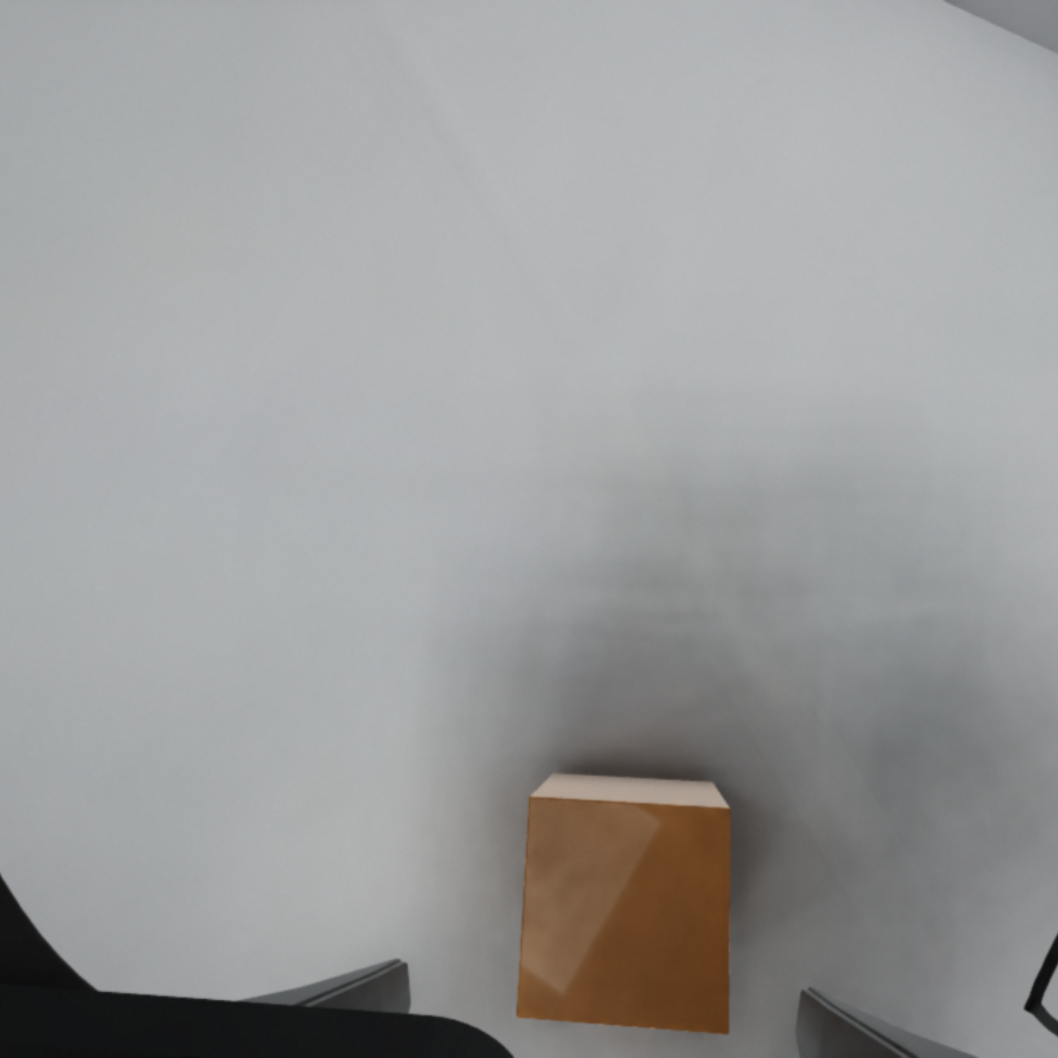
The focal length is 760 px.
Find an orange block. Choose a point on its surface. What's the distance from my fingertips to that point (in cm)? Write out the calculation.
Where the fingertips would meet: pixel (600, 994), depth ≈ 14.4 cm
Orange block: pixel (642, 901), depth ≈ 14.5 cm
Ahead = object depth - fingertip depth = 14.5 - 14.4 = 0.1 cm
Right of the fingertips ≈ 0.8 cm
Down from the fingertips ≈ -1.7 cm
Distance = √(ahead² + right² + down²) = √(0.1² + 0.8² + (-1.7)²) = 1.9 cm
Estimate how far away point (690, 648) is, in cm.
19.3
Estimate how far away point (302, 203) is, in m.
0.227
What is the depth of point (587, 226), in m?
0.219
